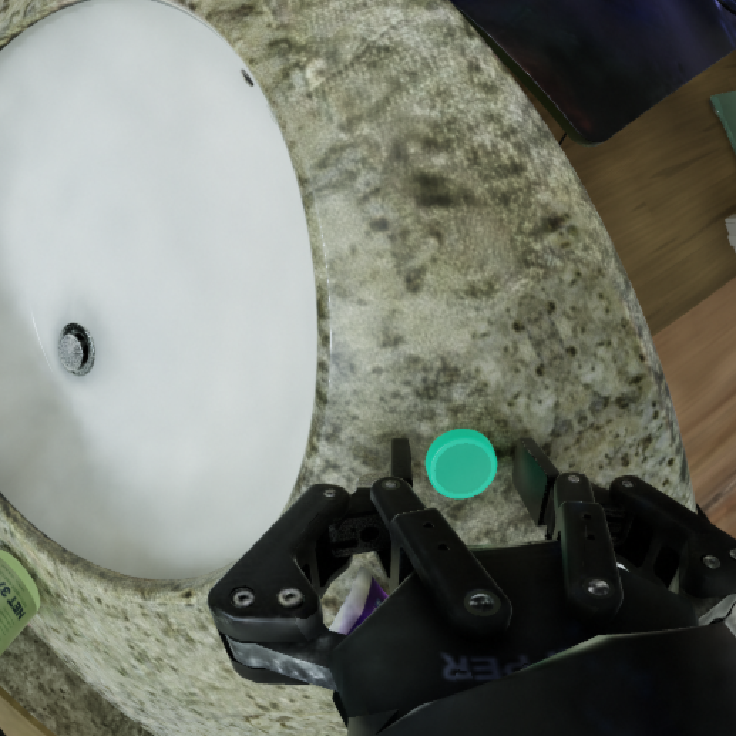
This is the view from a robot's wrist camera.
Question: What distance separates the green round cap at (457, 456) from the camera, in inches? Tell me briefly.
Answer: Depth: 6.4 inches.

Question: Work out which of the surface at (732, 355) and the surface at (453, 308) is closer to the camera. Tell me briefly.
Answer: The surface at (453, 308).

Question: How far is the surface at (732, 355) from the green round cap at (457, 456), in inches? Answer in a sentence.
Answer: I'd say 56.1 inches.

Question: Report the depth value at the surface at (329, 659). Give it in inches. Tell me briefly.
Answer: Estimated at 2.5 inches.

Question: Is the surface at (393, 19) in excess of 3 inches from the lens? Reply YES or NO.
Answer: YES

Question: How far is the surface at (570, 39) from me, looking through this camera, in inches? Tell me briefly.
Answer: Estimated at 8.5 inches.

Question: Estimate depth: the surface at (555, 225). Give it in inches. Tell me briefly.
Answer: Around 5.8 inches.

